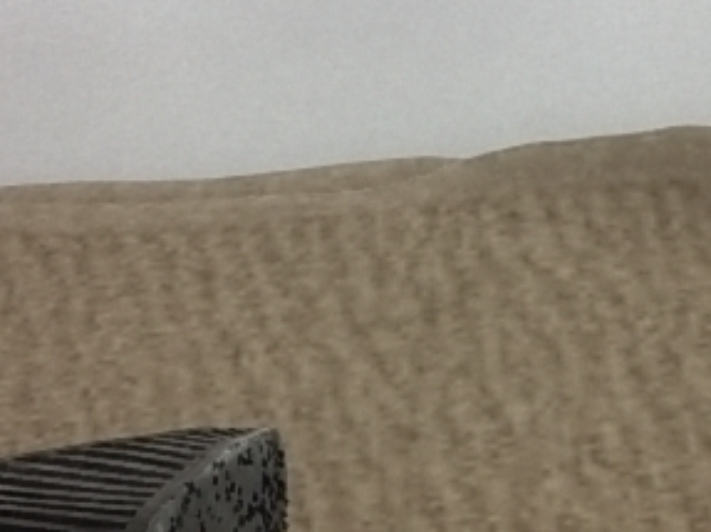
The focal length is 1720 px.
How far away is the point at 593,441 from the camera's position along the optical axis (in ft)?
1.05

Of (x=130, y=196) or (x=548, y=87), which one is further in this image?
(x=548, y=87)

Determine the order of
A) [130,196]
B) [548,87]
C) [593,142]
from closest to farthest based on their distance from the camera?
[593,142]
[130,196]
[548,87]

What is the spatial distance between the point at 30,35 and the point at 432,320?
17.0 cm

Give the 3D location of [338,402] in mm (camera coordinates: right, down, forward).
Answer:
(-3, 27, 338)

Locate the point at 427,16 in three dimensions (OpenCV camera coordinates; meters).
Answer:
(0.019, -0.066, 0.459)

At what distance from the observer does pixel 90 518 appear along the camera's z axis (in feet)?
0.43

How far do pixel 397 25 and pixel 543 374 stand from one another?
15.0 cm

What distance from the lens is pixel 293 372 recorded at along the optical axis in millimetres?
345

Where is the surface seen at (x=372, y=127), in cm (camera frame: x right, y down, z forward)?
(0.4, -3.4, 42.2)

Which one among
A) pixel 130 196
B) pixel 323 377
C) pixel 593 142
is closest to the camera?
pixel 323 377

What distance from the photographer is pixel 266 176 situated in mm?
402

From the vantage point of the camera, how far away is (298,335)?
35.4cm

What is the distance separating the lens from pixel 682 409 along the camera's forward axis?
0.32 m

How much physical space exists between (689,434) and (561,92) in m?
0.13

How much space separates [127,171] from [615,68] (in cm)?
12.4

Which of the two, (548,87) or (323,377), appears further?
(548,87)

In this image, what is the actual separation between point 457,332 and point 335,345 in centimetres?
2.5

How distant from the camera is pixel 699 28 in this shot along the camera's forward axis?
44.3cm

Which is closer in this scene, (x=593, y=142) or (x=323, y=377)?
(x=323, y=377)

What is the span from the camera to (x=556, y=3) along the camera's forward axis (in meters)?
0.46

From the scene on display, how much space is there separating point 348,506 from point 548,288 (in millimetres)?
68

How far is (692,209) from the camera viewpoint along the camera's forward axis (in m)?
0.37
